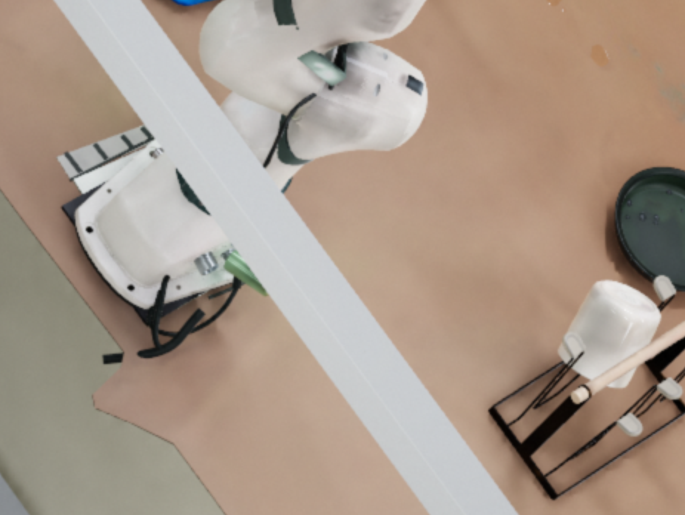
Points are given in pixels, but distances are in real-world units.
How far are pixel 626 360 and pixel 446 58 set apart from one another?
0.51m

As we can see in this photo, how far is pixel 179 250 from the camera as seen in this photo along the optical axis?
170.55 inches

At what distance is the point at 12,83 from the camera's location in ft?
14.57

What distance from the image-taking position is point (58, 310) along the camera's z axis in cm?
519.5

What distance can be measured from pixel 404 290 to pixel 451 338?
0.08m

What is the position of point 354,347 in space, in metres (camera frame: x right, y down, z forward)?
(0.009, 0.068, 2.978)

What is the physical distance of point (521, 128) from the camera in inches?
185.03

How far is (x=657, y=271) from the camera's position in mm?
4683

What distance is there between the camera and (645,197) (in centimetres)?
472.5

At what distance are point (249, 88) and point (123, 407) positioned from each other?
413mm

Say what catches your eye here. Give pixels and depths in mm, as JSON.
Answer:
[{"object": "black mug rack", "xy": [669, 351], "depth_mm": 4576}]

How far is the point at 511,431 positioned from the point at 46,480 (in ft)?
2.71

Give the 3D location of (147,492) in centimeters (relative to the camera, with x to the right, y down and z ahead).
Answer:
(-25.4, 30.5, 513.0)

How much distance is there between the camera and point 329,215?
453.4cm

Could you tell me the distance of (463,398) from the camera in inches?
177.12

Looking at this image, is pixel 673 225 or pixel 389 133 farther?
pixel 673 225

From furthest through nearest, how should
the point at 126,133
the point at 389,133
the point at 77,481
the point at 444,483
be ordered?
the point at 77,481 → the point at 126,133 → the point at 389,133 → the point at 444,483

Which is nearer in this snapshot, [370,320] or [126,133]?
[370,320]
